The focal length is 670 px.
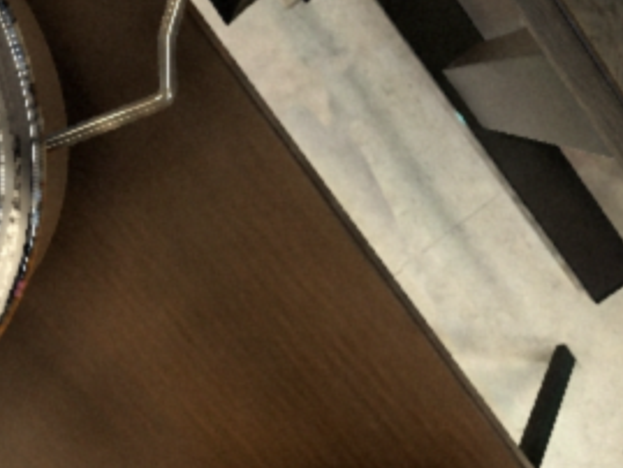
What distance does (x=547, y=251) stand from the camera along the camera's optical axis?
0.848 metres

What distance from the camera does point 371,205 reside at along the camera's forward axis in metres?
0.845

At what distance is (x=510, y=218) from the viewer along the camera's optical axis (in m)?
0.841

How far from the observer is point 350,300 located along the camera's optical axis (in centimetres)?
12.7

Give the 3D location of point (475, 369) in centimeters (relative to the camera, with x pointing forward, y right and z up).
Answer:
(88.4, 22.4, -18.6)

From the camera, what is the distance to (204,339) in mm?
130

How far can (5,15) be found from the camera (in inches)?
3.47

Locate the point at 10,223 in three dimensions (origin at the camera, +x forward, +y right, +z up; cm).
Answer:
(9.3, -4.1, 0.1)

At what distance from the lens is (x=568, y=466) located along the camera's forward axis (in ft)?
2.979

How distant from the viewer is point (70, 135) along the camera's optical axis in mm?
98

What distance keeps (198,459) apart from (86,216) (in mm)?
53

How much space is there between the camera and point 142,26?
11.8 centimetres

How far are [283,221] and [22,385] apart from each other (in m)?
0.062

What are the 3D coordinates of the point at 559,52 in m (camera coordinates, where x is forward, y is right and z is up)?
(0.092, 0.034, 0.025)

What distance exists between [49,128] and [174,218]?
26mm
